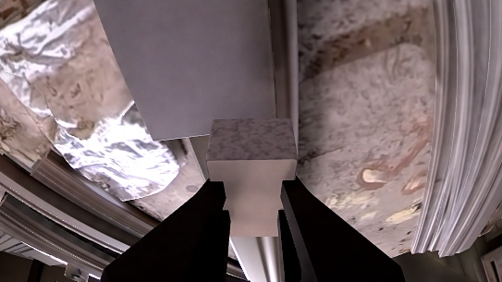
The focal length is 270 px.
the grey block at (178, 22) horizontal side vs hand - left
claw tip to the long grey strips at (26, 224) distance - 41cm
forward TCP travel left to the long grey moulding at (17, 180) - 7cm
the long grey moulding at (17, 180) left-right relation to gripper - left
